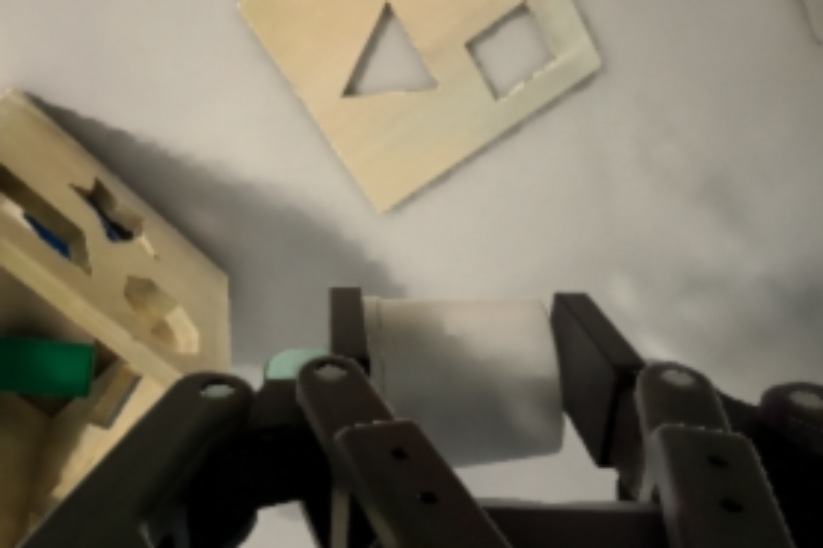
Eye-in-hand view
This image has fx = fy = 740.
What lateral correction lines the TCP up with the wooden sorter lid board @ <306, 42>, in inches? For the wooden sorter lid board @ <306, 42>: 1.5 inches to the left.
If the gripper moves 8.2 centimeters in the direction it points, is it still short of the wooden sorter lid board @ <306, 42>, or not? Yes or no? Yes.
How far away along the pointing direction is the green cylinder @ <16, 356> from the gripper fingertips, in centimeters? Still 17.2 centimeters.
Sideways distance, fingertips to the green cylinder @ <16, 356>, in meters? Roughly 0.183 meters to the left.
